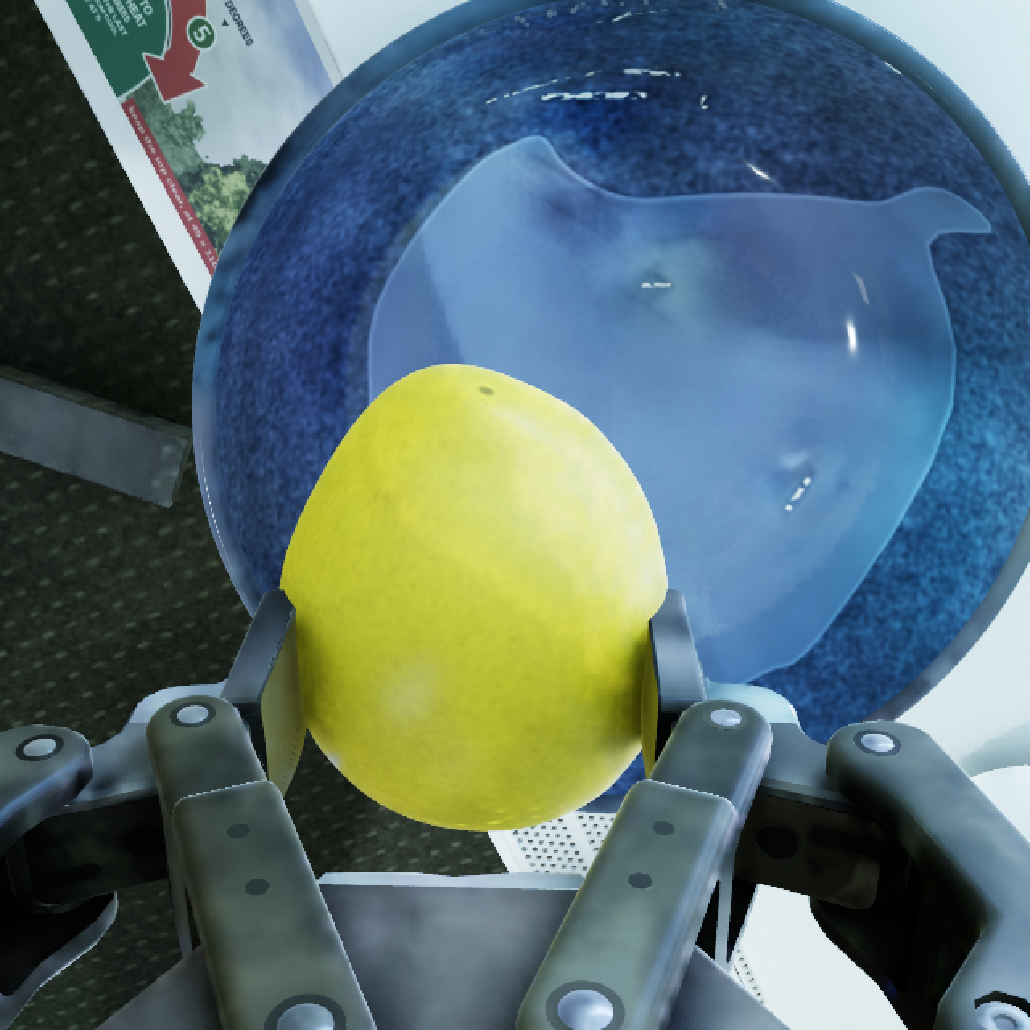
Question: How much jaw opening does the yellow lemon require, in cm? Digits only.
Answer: 5.8

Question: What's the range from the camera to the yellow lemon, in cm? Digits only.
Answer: 17.8

